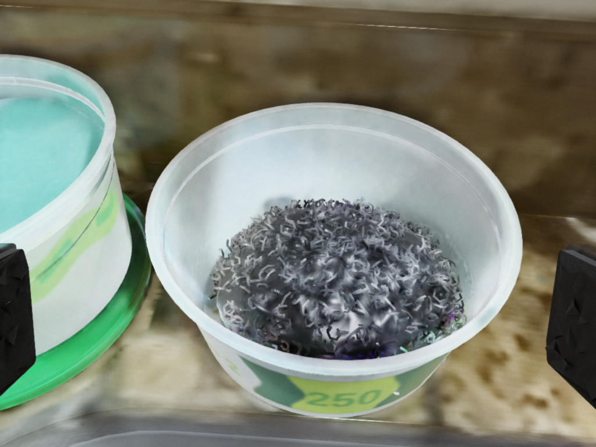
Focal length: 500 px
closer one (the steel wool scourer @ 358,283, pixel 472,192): the steel wool scourer @ 358,283
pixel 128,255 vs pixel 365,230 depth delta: 36 mm
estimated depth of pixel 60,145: 193 mm
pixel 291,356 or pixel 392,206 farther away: pixel 392,206
